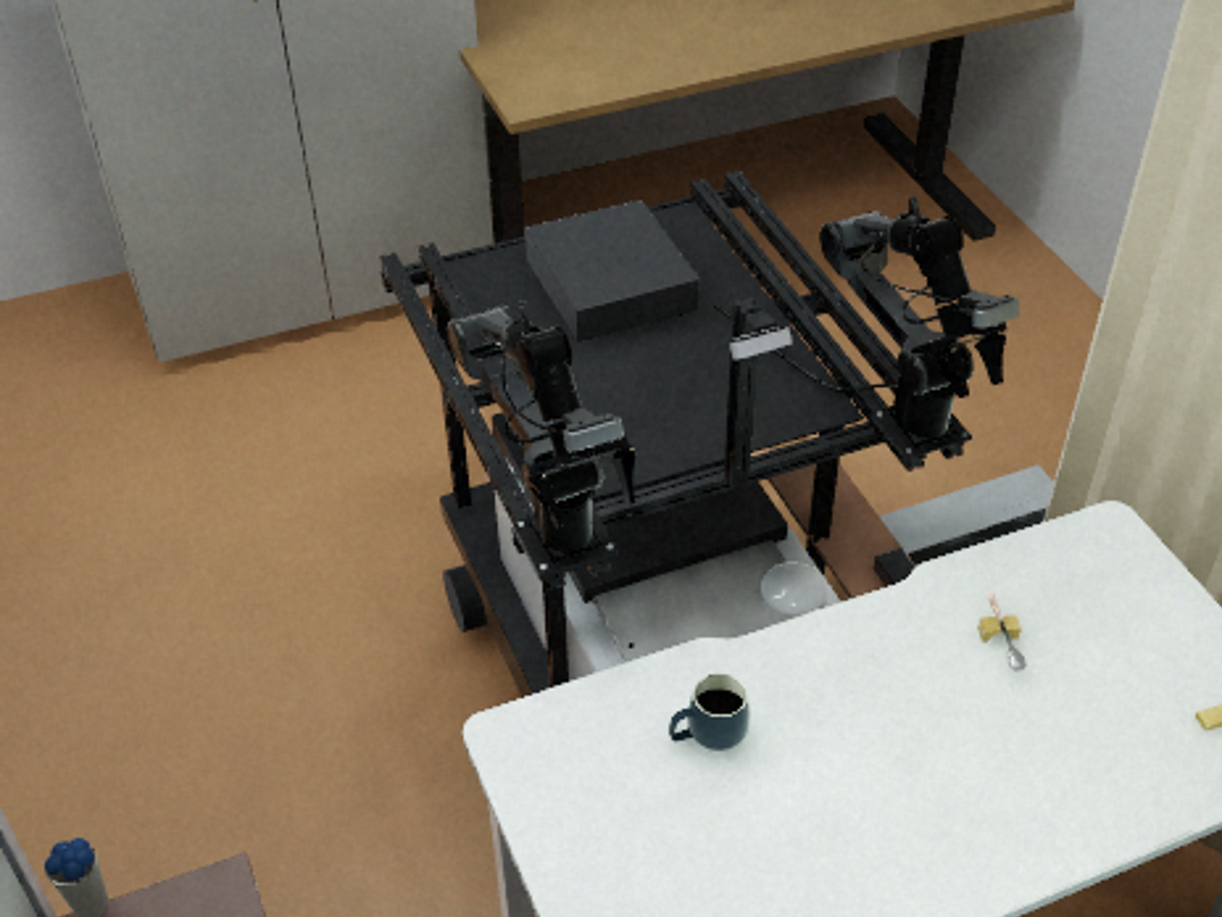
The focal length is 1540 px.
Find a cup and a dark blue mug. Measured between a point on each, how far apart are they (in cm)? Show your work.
Cup: pixel (93, 886), depth: about 212.1 cm
Dark blue mug: pixel (709, 723), depth: about 216.7 cm
Gap across the image: about 87.6 cm
Depth gap = 216.7 - 212.1 = 4.6 cm
Total distance = sqrt(gap across the image^2 + depth gap^2) = sqrt(87.6^2 + 4.6^2) = 87.7 cm
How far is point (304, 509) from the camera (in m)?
3.59
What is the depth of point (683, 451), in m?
2.47
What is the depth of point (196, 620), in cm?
334.7
